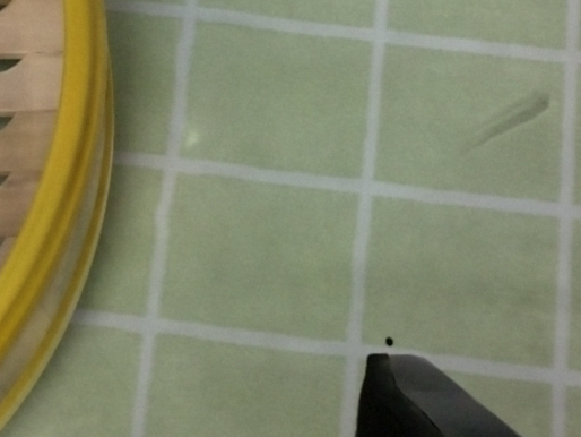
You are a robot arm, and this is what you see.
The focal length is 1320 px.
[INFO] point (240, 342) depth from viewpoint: 31.0 centimetres
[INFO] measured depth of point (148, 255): 31.2 centimetres
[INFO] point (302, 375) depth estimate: 30.9 centimetres
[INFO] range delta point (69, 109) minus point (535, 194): -7.6 centimetres
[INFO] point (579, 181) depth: 32.7 centimetres
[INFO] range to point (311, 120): 32.4 centimetres
